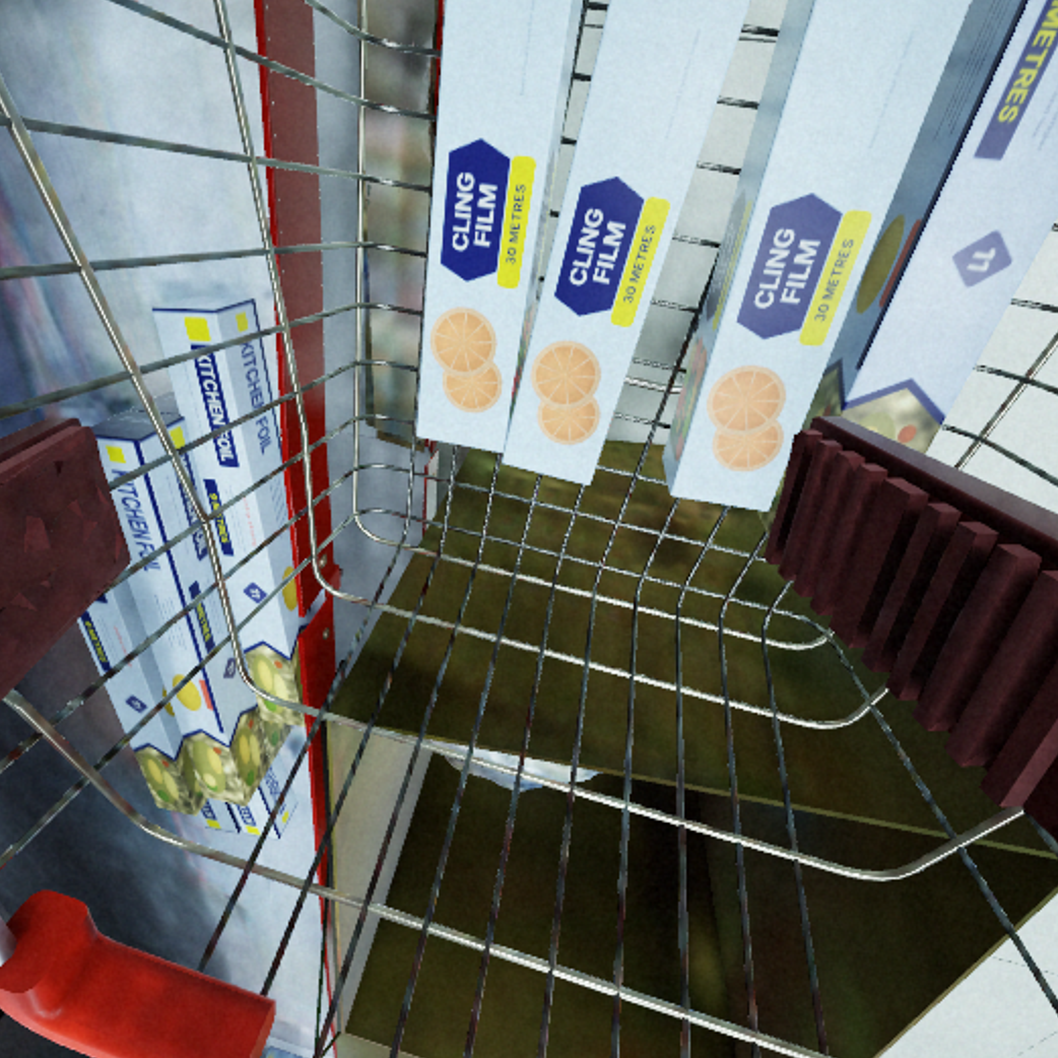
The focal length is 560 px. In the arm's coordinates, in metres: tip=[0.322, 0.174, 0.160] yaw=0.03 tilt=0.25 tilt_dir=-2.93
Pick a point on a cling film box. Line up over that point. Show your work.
Cling film box: at (502, 226)
Spot straight below the gripper: (554, 298)
Error right in the image ≈ -0.022 m
Error up in the image ≈ 0.026 m
Image right, in the arm's axes = (cos(yaw), sin(yaw)) = (cos(0.03), sin(0.03)) = (1.000, 0.030)
Image up, in the arm's axes = (-sin(yaw), cos(yaw)) = (-0.030, 1.000)
Move = error right · image right + error up · image up = -0.022 · (1.000, 0.030) + 0.026 · (-0.030, 1.000) = (-0.023, 0.025) m
New position = tip + move = (0.322, 0.174) + (-0.023, 0.025) = (0.299, 0.199) m
Length of the move = √((-0.023)² + 0.025²) = 0.034 m
Lined up already (within 0.02 m)? 0.034 ≥ 0.02, so no
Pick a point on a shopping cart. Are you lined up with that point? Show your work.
Shopping cart: at (102, 1008)
Spot straight below the gripper: (554, 298)
Error right in the image ≈ -0.106 m
Error up in the image ≈ -0.181 m
Image right, in the arm's axes = (cos(yaw), sin(yaw)) = (cos(0.03), sin(0.03)) = (1.000, 0.030)
Image up, in the arm's axes = (-sin(yaw), cos(yaw)) = (-0.030, 1.000)
Move = error right · image right + error up · image up = -0.106 · (1.000, 0.030) + (-0.181) · (-0.030, 1.000) = (-0.101, -0.184) m
New position = tip + move = (0.322, 0.174) + (-0.101, -0.184) = (0.221, -0.010) m
Length of the move = √((-0.101)² + (-0.184)²) = 0.210 m
Lined up (within 0.02 m)? 0.210 ≥ 0.02, so no
